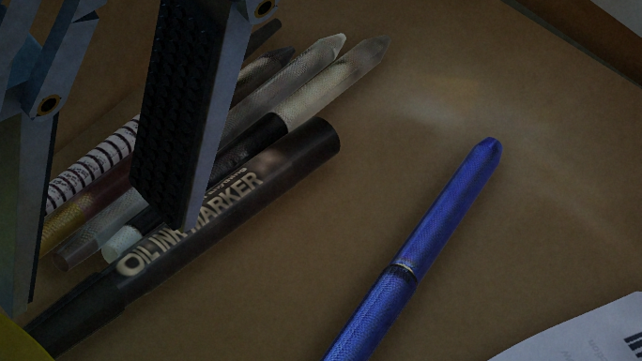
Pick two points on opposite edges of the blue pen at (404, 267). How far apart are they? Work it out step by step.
True span: about 1.1 cm
Endpoints: (392, 258), (422, 279)
Span in pixels = sqrt((422 - 392)^2 + (279 - 258)^2) = 37 px
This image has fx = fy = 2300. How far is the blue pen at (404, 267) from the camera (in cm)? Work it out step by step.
Depth = focal length * true span / span in pixels = 2300 * 1.1 / 37 = 68.4 cm
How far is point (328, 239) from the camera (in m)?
0.728
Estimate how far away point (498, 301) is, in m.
0.725
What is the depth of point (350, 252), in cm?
72.6
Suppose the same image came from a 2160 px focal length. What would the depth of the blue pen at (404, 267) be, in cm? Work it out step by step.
Depth = focal length * true span / span in pixels = 2160 * 1.1 / 37 = 64.2 cm
